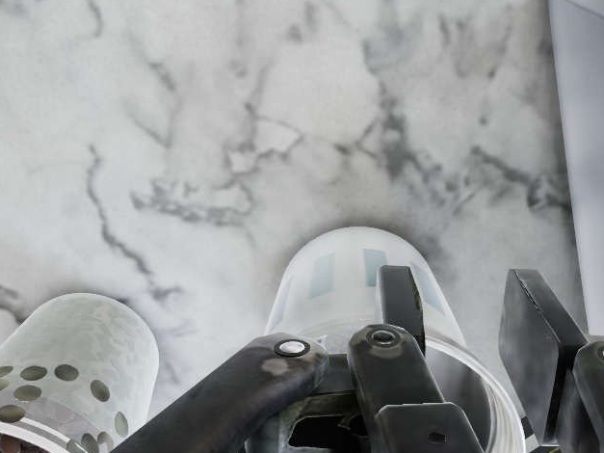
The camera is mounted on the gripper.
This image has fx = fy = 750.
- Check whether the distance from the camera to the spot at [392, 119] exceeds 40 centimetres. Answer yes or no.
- No
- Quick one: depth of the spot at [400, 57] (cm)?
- About 30.5 centimetres
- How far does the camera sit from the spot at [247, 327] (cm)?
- About 35.2 centimetres
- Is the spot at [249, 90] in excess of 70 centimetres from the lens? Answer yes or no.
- No
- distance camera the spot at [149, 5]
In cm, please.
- About 30.1 centimetres
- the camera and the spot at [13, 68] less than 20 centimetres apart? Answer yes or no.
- No
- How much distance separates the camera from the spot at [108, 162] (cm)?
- About 32.5 centimetres
